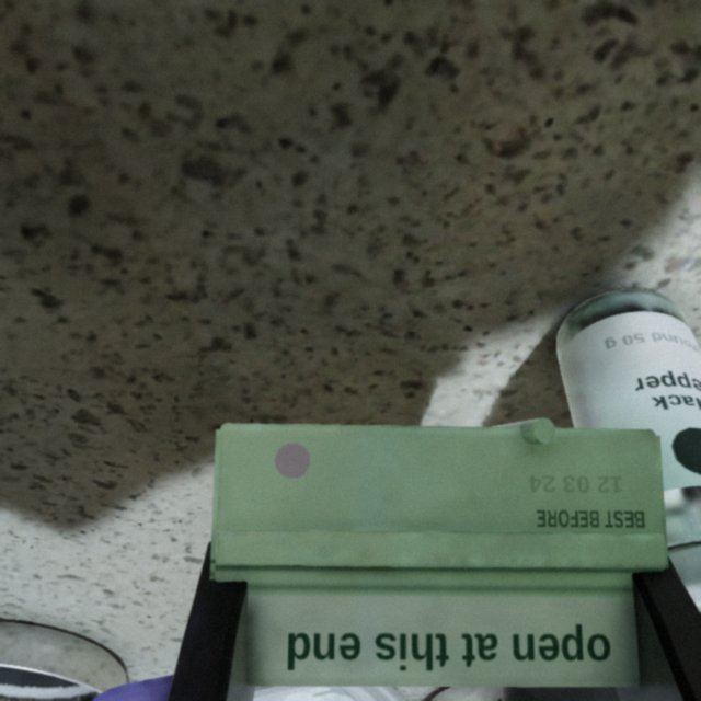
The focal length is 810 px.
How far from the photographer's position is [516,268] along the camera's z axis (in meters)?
0.248

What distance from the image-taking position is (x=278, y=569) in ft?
0.381

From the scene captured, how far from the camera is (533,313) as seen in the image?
10.31 inches

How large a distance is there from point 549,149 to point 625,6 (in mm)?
40

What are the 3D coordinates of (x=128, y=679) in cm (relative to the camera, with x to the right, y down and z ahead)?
(-13.4, 19.9, 48.9)

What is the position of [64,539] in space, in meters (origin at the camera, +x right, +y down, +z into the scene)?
(-0.130, 0.086, 0.367)

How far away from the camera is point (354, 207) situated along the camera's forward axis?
0.231 meters

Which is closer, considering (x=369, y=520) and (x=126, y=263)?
(x=369, y=520)

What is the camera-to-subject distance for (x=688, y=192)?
0.744 ft

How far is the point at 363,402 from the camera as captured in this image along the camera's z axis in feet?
0.968

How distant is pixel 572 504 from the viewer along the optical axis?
120 millimetres

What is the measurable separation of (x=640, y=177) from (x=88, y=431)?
0.699 feet

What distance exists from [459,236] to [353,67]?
0.202ft

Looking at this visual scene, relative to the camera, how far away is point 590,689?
0.397 metres

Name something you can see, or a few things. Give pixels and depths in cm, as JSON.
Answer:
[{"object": "green juice box", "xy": [391, 509], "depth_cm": 11.8}]

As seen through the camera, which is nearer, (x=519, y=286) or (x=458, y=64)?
(x=458, y=64)

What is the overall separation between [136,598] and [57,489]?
0.101 m

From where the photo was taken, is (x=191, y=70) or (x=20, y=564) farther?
(x=20, y=564)
